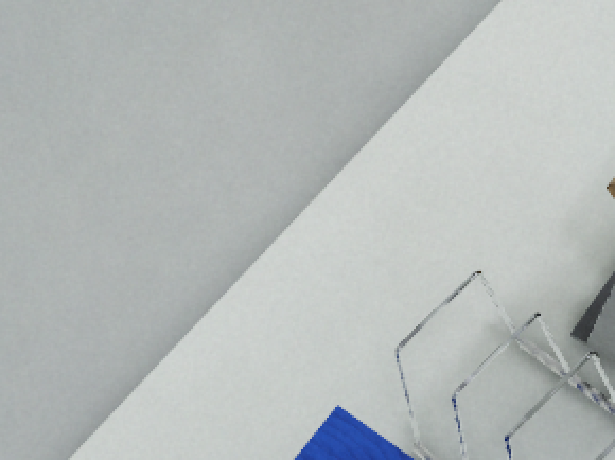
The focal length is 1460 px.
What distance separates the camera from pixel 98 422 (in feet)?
2.762

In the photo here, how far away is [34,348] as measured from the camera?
758 mm

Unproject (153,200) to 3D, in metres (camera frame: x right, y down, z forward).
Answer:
(-0.080, -0.015, 0.763)

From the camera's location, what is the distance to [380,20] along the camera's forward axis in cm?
82.7

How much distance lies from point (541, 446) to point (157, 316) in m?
0.226

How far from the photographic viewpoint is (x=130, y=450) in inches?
32.48

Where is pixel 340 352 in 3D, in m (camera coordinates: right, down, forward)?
(0.019, 0.069, 0.821)

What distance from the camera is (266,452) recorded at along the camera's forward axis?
2.636 feet

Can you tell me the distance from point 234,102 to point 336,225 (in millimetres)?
125

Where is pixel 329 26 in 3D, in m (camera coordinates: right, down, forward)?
(0.012, -0.110, 0.794)

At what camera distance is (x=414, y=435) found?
770 millimetres

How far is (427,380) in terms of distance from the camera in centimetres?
80.0

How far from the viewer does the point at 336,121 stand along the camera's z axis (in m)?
0.851

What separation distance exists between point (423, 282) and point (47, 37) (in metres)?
0.283

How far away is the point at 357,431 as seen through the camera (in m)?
0.670
